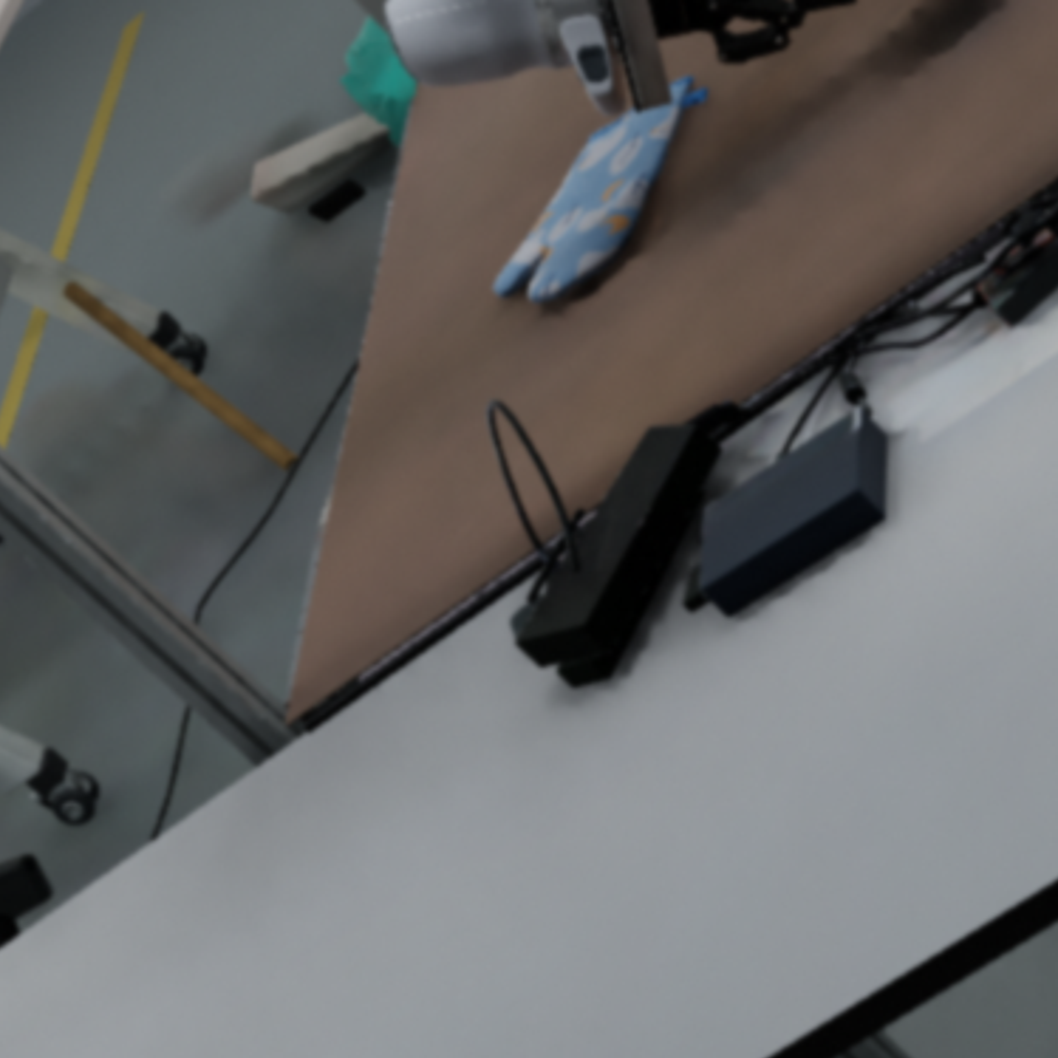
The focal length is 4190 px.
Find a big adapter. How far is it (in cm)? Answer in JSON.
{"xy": [640, 547], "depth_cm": 304.6}
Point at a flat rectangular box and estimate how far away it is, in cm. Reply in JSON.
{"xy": [827, 468], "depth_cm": 293.5}
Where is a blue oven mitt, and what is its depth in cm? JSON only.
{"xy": [581, 236], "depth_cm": 357.3}
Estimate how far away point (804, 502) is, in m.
2.925
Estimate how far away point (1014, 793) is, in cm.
253.3
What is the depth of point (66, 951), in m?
3.418
